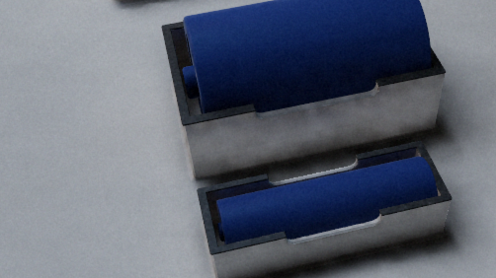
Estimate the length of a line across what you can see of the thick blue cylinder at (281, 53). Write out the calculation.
Real size ≈ 6.1 cm
Edges: (182, 71), (427, 27)
Apparent size = √((427 - 182)² + (71 - 27)²) = 249 px
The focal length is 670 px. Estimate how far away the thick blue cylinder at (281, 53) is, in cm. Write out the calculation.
Distance = focal length × real size / apparent size = 670 × 6.1 / 249 = 16.4 cm
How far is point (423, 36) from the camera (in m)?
0.163
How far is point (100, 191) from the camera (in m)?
0.170
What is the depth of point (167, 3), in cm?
22.2
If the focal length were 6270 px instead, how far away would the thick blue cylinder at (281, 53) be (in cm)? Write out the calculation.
Distance = focal length × real size / apparent size = 6270 × 6.1 / 249 = 153.6 cm
